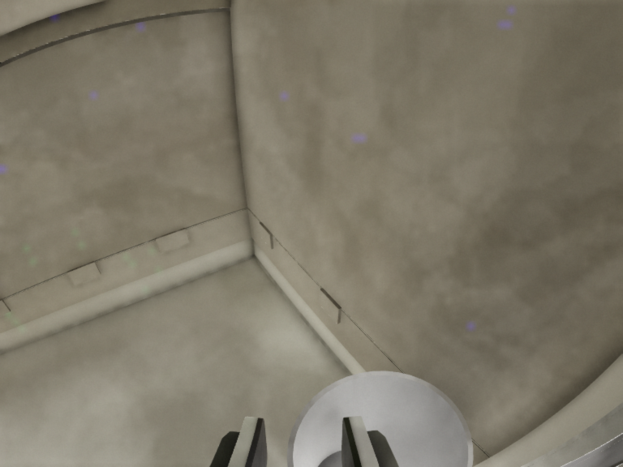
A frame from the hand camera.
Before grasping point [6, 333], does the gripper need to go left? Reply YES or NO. YES
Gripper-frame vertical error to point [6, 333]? down: 1.9 centimetres
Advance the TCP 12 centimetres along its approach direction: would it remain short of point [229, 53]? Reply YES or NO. NO
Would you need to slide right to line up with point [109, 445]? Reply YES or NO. NO
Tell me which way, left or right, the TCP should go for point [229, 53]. left
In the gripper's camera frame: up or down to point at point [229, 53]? up
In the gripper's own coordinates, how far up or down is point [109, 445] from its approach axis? down: 7.4 centimetres
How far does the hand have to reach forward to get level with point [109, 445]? approx. 5.7 centimetres
